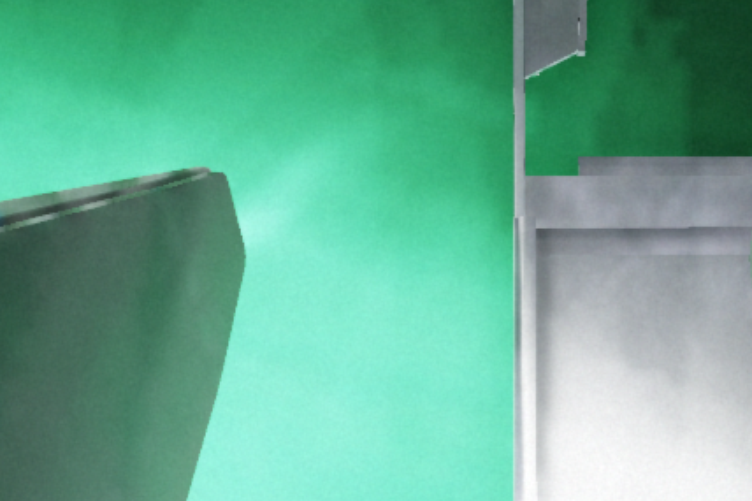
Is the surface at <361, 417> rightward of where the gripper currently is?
No
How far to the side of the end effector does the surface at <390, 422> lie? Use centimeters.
Left by 1.7 cm
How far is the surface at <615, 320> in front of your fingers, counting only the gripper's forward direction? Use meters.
Approx. 0.014 m
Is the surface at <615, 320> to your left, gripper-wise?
No
